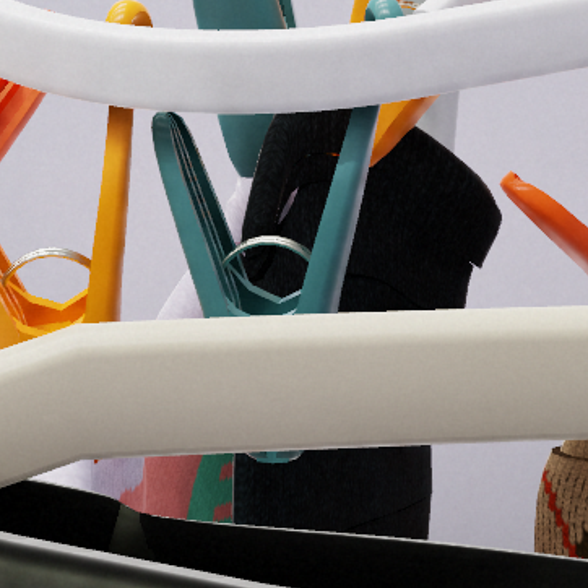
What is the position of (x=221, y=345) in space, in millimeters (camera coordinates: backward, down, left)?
(-315, 5, 8)

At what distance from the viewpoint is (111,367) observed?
0.314 meters

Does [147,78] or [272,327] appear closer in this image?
[272,327]

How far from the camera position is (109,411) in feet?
1.035

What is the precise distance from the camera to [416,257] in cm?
59.9

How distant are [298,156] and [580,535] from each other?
99 millimetres

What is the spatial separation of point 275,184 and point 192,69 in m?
0.121

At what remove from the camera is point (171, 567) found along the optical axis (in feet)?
1.031

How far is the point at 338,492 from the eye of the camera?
1.973 feet

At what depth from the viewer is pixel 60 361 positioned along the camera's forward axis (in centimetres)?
31.3

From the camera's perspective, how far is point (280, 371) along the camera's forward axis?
316mm

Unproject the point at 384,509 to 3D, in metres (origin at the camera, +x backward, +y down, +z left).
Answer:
(-0.621, 0.045, -0.019)

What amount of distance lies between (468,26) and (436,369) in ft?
0.469

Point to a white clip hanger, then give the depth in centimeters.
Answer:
(2,72), 47.0 centimeters

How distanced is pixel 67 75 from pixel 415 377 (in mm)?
156

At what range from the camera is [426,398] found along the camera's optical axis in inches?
12.55
